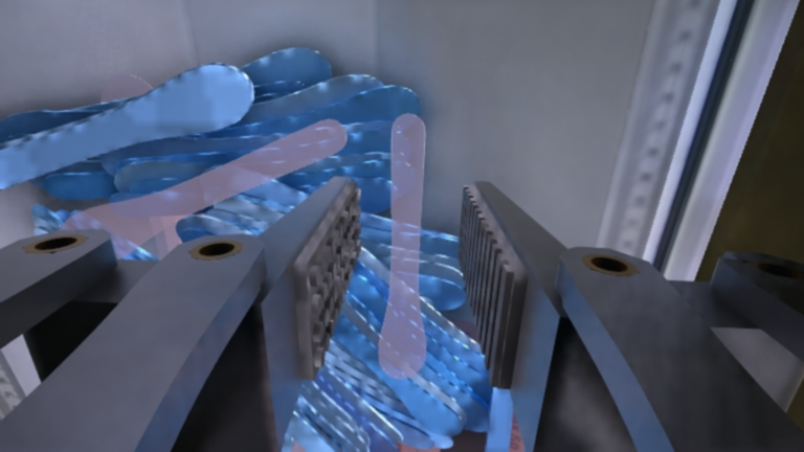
quick one: wrist camera frame, up or down for the fingers to point at the pink spatula at pixel x=393, y=355
down
Give me the side offset to the blue spatula at pixel x=199, y=108, measured from the fingertips. Answer in cm.
7.9 centimetres to the left
Forward gap along the gripper's axis between gripper tips and the blue spatula at pixel x=199, y=108, in cm?
4.4 centimetres
